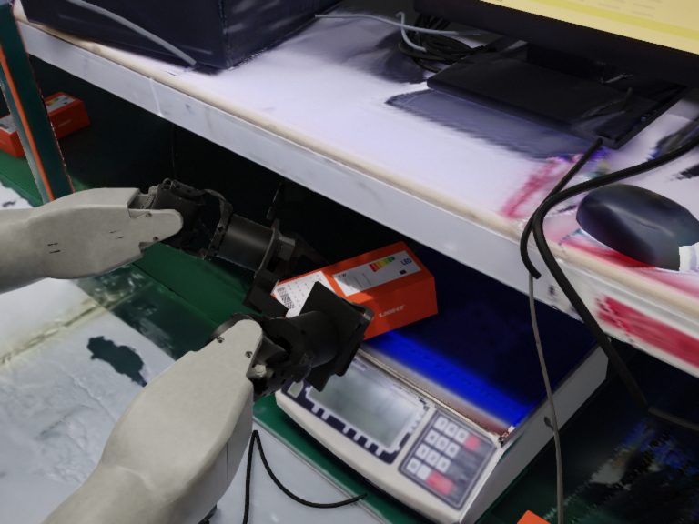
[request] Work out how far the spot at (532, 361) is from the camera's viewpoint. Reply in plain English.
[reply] It's roughly 93.5 cm from the lens.
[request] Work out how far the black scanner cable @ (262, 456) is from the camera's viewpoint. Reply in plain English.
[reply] It's roughly 99.1 cm from the lens.
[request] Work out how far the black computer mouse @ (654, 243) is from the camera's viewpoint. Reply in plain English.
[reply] It's roughly 58.5 cm from the lens.
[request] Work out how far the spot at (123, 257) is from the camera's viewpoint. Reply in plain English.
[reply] It's roughly 94.0 cm from the lens.
